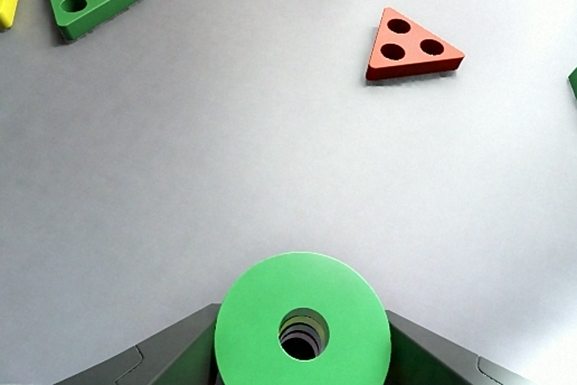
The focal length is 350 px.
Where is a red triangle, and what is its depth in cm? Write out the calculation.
Pixel: (412, 33)
Edges: (374, 42), (459, 66)
Apparent size = √((459 - 374)² + (66 - 42)²) = 88 px
True size ≈ 4.7 cm
Distance from the camera = focal length × true size / apparent size = 350 × 4.7 / 88 = 18.7 cm
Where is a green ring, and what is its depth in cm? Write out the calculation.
Pixel: (352, 369)
Edges: (213, 344), (391, 344)
Apparent size = 391 - 213 = 178 px
True size ≈ 4.4 cm
Distance from the camera = focal length × true size / apparent size = 350 × 4.4 / 178 = 8.7 cm
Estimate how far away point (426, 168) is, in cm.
15.8
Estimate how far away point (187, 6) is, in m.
0.20
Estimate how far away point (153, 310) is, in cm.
12.2
